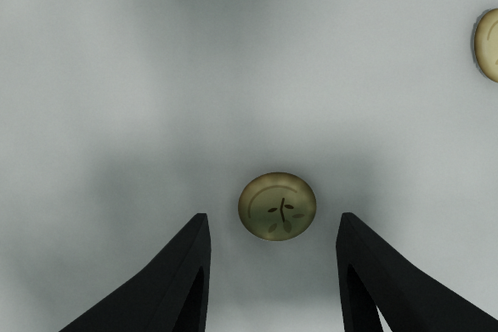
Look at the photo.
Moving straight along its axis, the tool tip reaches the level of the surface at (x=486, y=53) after 2cm.
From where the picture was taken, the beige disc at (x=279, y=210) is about 10cm away.
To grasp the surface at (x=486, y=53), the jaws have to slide right.
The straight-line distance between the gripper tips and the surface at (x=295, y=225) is 1cm.
